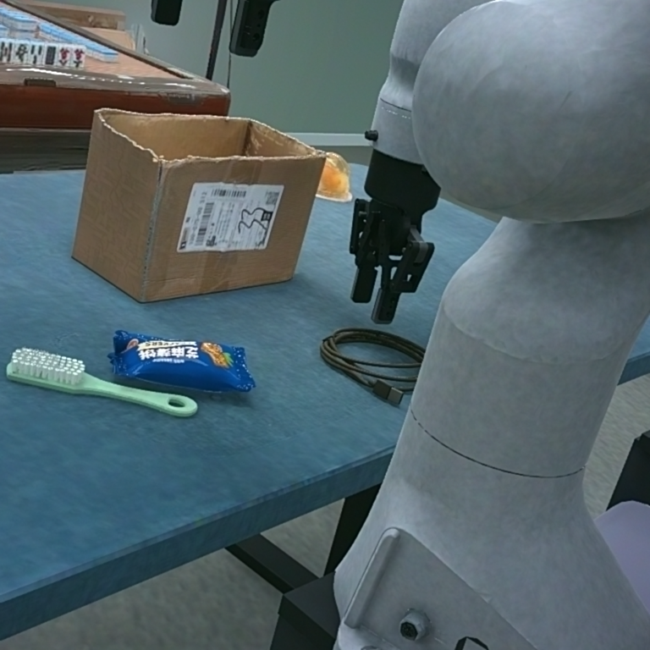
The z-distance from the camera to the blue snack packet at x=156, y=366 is 85 cm.
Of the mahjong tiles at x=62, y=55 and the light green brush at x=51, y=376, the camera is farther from the mahjong tiles.
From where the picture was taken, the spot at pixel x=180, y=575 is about 187 cm away.
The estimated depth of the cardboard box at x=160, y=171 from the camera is 98 cm.
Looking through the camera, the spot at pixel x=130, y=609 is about 175 cm away.
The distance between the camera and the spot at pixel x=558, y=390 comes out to 54 cm.
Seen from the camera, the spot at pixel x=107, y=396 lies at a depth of 84 cm.
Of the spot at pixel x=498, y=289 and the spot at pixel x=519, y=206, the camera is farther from the spot at pixel x=498, y=289.
